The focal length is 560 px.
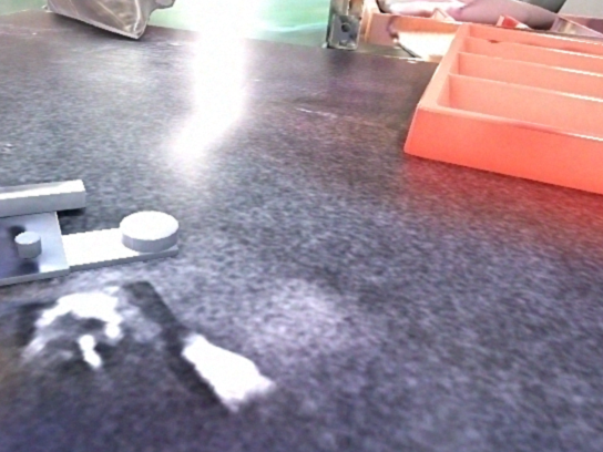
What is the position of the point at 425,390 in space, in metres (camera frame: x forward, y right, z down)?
(0.194, 0.042, 0.056)

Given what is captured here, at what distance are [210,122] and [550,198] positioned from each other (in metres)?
0.233

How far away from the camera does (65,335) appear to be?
19.6 centimetres

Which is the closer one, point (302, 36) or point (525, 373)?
point (525, 373)

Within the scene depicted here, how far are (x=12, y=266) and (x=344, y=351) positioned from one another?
13.5 cm

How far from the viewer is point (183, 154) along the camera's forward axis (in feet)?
1.148

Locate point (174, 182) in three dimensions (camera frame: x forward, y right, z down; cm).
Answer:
(31.4, -7.2, -2.5)

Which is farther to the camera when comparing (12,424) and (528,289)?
(528,289)

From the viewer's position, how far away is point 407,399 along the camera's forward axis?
0.620ft

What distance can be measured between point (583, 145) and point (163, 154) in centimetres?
26.2

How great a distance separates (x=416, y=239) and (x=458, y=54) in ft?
1.133

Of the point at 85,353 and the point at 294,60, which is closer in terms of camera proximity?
the point at 85,353

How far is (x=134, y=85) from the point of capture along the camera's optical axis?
470 millimetres

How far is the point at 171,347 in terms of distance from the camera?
0.197 m

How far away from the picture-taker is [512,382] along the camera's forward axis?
0.663 ft

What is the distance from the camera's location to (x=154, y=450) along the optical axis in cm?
15.9

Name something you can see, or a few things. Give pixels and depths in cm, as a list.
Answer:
- coral-orange tray (569, 116): 45.5 cm
- small grey mechanism (17, 224): 24.8 cm

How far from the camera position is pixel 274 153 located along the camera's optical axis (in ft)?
1.206
